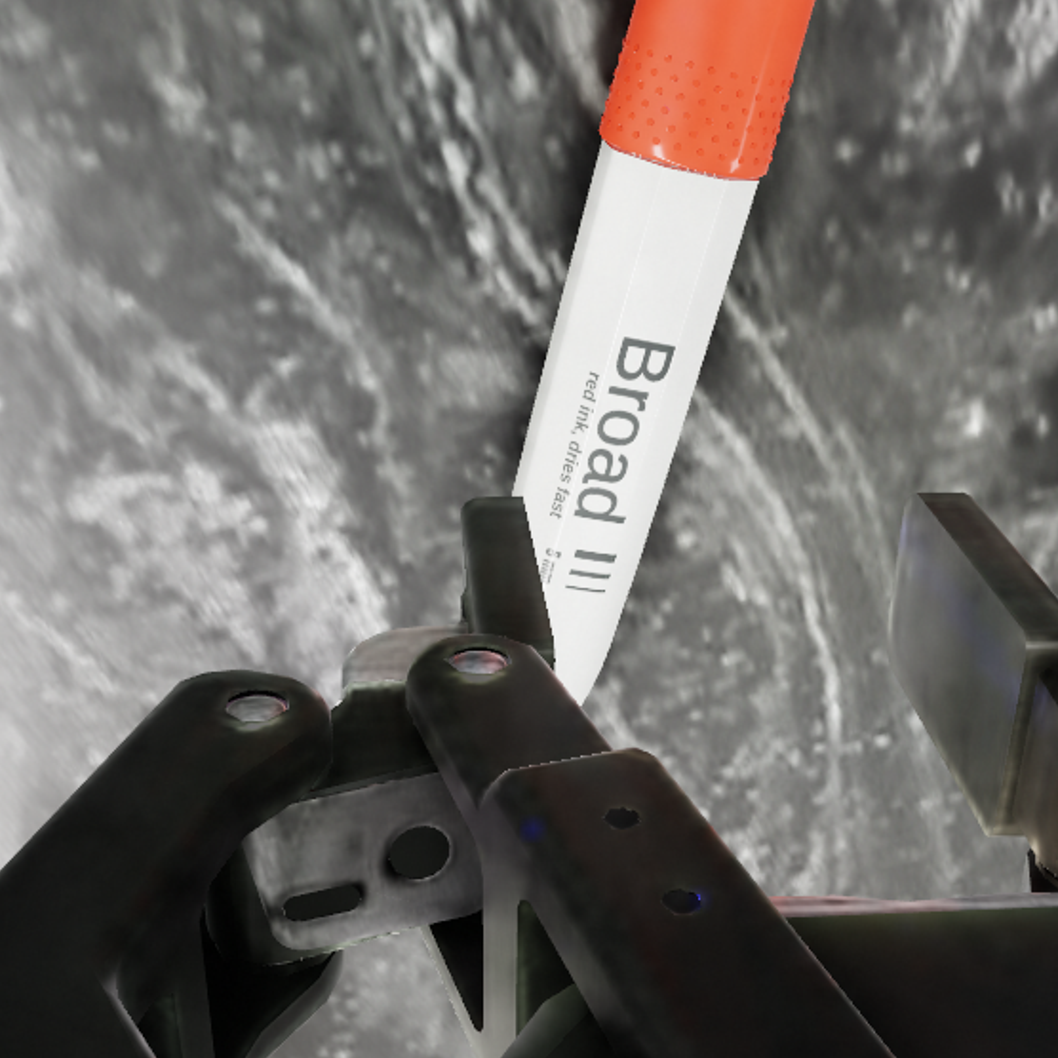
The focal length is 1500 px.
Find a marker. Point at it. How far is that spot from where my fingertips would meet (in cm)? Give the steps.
Where the fingertips would meet: pixel (707, 564), depth ≈ 17.1 cm
Marker: pixel (604, 347), depth ≈ 19.8 cm
Forward = object depth − fingertip depth = 19.8 − 17.1 = 2.7 cm
Right of the fingertips ≈ -0.9 cm
Down from the fingertips ≈ -3.0 cm
Total distance = √(forward² + right² + down²) = √(2.7² + (-0.9)² + (-3.0)²) = 4.1 cm
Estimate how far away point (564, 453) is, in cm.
20.6
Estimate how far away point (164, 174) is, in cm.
20.1
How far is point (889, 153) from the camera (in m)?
0.202
